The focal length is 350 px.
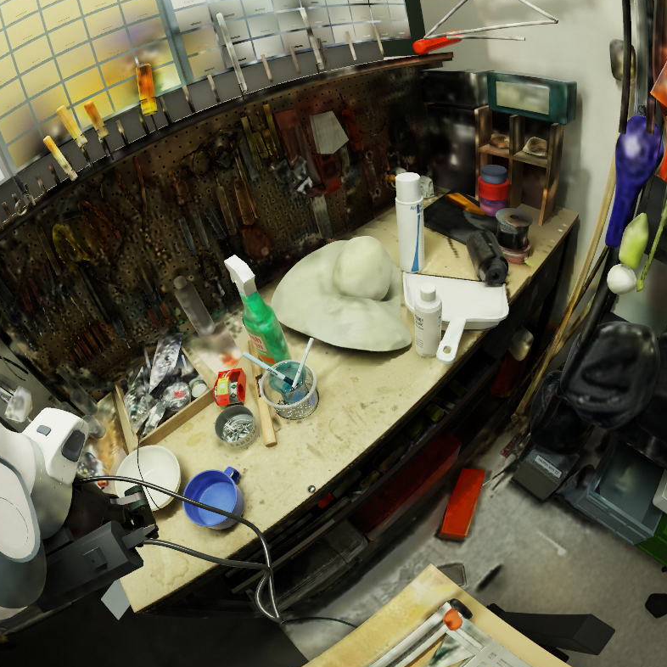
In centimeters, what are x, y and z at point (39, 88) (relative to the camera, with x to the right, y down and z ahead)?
(-43.1, -34.5, 28.4)

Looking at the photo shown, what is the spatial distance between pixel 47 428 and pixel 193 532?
390 mm

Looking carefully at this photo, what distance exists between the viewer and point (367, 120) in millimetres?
903

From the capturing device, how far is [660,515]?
0.748m

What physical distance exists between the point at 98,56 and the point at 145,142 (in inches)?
6.73

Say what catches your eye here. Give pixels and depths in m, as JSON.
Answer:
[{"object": "grey round tin", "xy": [236, 423], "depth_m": 0.668}, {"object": "wide-brimmed hat", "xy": [361, 299], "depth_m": 0.761}, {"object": "tall white spray can", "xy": [408, 224], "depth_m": 0.788}]

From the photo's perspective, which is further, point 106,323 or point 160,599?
point 106,323

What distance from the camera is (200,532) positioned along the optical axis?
51.8 cm

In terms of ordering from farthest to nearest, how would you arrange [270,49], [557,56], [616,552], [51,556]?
[616,552] → [557,56] → [270,49] → [51,556]

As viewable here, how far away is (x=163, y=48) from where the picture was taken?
1.220ft

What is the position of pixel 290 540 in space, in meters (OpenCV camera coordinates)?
(-0.079, 0.395, 0.584)

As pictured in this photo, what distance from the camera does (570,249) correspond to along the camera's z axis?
108.0cm

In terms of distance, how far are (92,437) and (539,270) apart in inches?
47.99

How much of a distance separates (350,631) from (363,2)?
6.308 ft

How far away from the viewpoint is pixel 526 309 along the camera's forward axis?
96.4 centimetres

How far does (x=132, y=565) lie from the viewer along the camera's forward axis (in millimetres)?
194

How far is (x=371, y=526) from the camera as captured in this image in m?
0.956
